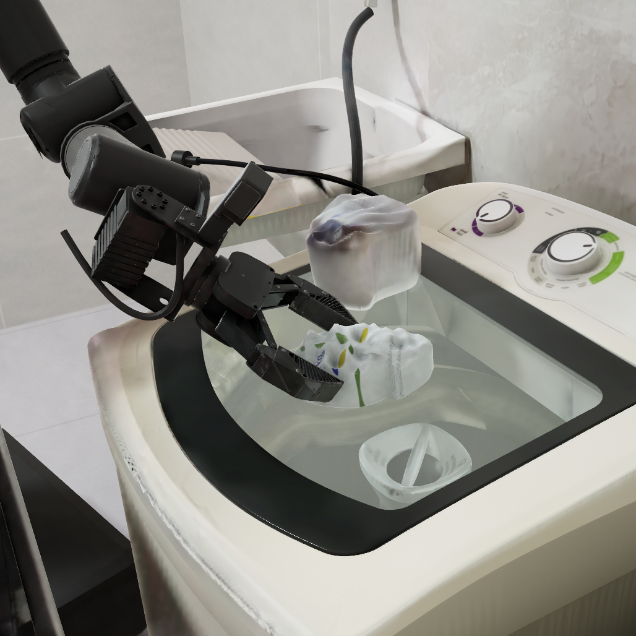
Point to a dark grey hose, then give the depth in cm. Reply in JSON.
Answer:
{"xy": [357, 176], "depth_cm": 135.0}

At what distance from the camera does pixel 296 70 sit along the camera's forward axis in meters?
2.00

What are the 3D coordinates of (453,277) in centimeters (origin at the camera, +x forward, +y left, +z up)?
(106.6, -16.0, 4.8)

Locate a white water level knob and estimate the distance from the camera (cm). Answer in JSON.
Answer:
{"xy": [502, 215], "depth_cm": 112.2}

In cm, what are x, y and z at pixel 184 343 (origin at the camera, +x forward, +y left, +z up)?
(103.1, 15.1, -2.9)

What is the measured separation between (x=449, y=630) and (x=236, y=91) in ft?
6.24

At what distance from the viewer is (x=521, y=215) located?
3.730 ft

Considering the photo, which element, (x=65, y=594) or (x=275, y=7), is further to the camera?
(x=275, y=7)

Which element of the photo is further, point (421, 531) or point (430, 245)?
point (430, 245)

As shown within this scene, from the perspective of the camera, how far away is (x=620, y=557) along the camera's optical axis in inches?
30.97

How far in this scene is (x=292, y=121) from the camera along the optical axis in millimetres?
1802

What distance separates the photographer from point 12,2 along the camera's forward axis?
1.10 m

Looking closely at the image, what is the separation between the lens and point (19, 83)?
1.16m

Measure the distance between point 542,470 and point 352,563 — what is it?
0.18 metres

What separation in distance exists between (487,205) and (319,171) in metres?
0.31

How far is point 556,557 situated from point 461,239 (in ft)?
1.67

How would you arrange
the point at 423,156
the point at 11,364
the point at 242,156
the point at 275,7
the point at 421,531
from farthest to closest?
1. the point at 11,364
2. the point at 275,7
3. the point at 242,156
4. the point at 423,156
5. the point at 421,531

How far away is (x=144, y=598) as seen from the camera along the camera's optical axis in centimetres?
112.7

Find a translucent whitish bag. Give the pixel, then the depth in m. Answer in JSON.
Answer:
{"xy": [367, 237], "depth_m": 0.982}

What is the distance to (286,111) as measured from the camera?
178.8cm

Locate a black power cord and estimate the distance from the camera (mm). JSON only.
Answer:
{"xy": [333, 178], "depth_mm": 1335}
